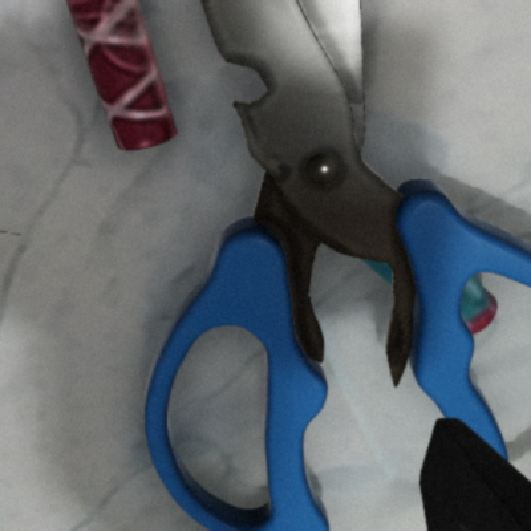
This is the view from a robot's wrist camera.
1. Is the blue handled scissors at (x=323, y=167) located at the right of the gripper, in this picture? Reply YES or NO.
YES
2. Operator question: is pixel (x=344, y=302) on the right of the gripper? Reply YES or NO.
YES
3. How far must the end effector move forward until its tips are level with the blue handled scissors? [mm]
83
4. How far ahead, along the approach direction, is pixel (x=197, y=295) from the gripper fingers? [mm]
82
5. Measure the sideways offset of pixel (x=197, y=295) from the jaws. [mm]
9 right
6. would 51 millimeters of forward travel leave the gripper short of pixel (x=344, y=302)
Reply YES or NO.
YES
